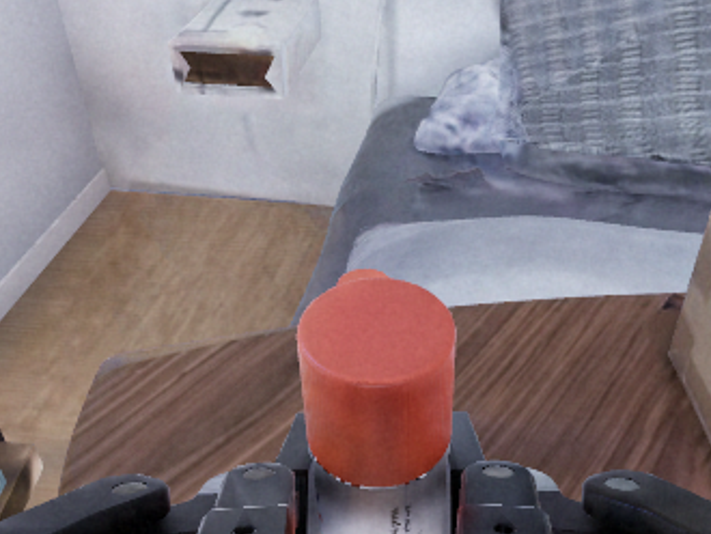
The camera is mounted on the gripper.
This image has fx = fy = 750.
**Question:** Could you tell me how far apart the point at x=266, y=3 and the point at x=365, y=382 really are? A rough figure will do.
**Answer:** 198 cm

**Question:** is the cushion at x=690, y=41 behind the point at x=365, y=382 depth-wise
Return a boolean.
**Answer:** true

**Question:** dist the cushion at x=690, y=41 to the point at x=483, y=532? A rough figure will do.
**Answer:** 141 cm

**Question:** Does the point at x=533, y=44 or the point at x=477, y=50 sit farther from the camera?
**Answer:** the point at x=477, y=50

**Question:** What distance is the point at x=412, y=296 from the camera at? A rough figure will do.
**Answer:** 13 cm

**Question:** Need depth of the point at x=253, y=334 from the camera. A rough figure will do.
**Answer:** 47 cm

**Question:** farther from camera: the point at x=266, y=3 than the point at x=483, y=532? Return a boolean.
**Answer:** true

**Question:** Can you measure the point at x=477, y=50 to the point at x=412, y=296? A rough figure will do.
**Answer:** 202 cm

